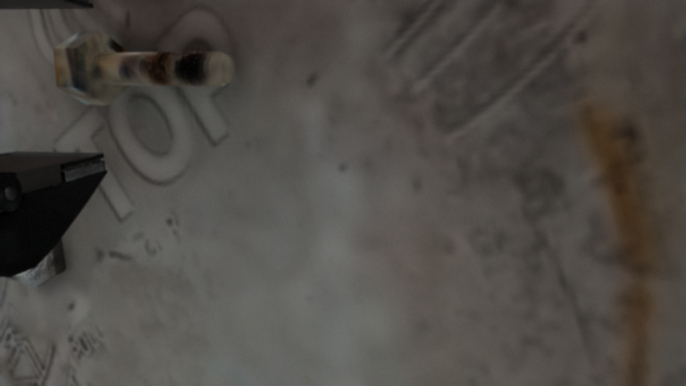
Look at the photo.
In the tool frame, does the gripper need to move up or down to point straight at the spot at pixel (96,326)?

Move the gripper down.

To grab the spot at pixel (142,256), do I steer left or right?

The spot at pixel (142,256)? right.

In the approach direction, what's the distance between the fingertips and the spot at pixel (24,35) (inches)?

Roughly 1 inch.

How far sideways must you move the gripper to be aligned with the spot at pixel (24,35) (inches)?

Approximately 1 inch to the left.

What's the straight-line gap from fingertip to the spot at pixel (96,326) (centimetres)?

Looks like 8 centimetres.

